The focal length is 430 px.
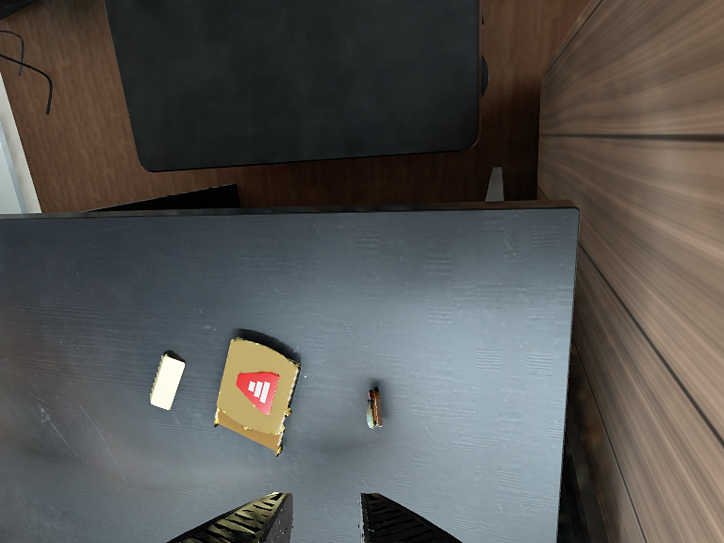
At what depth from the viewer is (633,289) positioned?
22.1 cm

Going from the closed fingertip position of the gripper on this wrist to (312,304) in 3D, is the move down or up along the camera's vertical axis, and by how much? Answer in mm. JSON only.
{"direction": "up", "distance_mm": 55}

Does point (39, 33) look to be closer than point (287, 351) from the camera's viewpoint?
No

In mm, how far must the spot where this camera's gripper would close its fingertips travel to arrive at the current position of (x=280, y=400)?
72

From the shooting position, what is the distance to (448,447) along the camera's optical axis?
0.18 m

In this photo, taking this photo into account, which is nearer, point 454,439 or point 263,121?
point 454,439

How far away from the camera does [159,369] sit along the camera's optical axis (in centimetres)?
21.5

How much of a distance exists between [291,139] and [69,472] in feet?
1.67

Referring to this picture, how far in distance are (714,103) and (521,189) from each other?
2.414 ft

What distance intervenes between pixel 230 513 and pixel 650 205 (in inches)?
8.24

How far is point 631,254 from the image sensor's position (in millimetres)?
225

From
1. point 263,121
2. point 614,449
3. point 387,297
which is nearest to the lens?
point 387,297

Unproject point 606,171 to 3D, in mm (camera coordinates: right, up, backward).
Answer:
(160, 66, -278)

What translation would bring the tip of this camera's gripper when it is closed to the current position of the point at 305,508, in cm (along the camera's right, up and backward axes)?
(-1.8, -5.2, -9.2)

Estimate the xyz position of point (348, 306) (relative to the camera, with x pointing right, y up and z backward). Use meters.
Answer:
(-0.006, -0.015, -0.175)

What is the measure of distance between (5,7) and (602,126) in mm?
1310

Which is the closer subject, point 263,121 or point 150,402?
point 150,402

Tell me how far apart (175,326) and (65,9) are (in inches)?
47.92

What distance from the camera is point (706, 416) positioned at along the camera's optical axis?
0.465ft

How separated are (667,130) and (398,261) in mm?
127

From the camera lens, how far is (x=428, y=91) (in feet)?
1.88

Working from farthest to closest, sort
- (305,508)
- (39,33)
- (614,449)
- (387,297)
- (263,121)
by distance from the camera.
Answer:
(39,33)
(263,121)
(614,449)
(305,508)
(387,297)

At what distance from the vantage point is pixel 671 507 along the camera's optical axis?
169 mm

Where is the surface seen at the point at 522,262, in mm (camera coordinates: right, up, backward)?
(56, 3, -149)

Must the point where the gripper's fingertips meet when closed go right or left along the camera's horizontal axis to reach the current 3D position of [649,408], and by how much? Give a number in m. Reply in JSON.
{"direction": "right", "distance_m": 0.143}

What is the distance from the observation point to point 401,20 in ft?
1.82

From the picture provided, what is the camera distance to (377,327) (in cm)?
17.4
